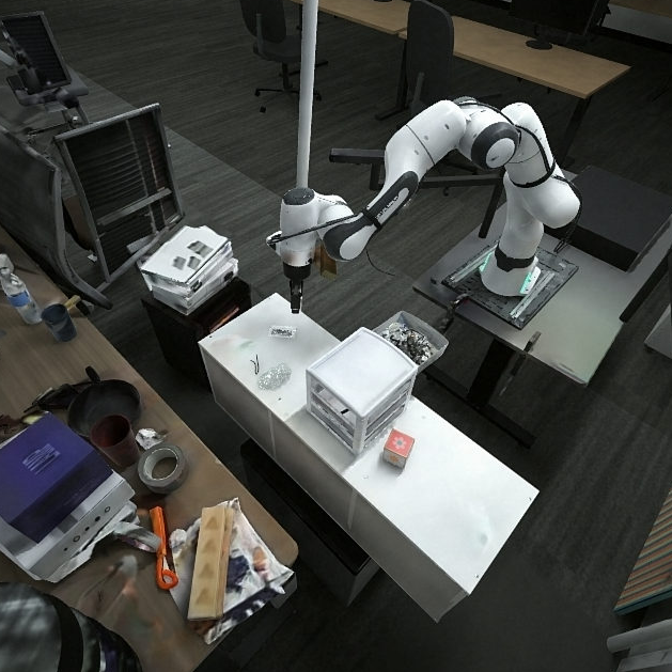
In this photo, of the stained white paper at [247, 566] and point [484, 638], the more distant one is point [484, 638].
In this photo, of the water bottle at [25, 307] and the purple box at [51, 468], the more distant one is the water bottle.
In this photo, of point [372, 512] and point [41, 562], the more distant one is point [372, 512].
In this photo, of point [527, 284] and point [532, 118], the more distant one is point [527, 284].
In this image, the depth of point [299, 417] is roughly 45.1 inches.
